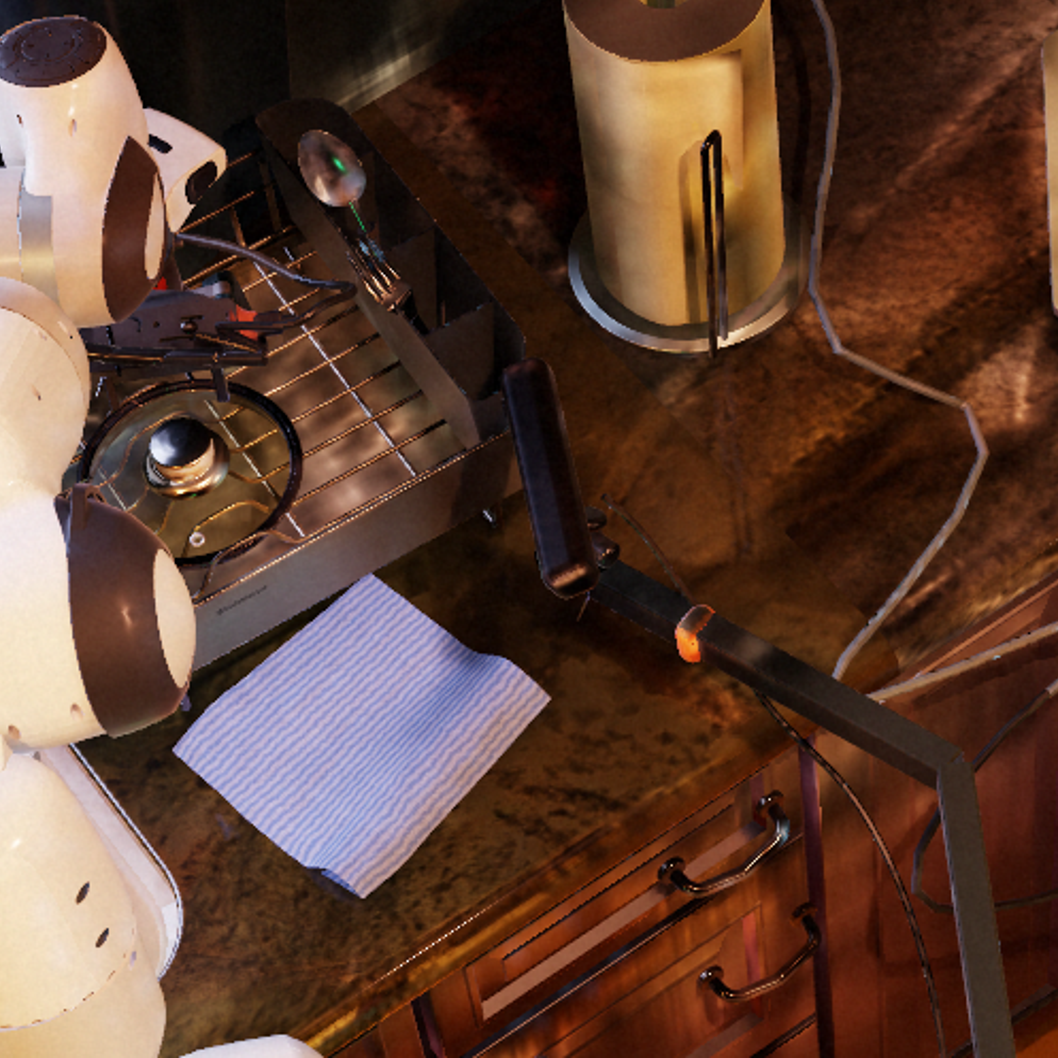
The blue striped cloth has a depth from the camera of 8 feet.
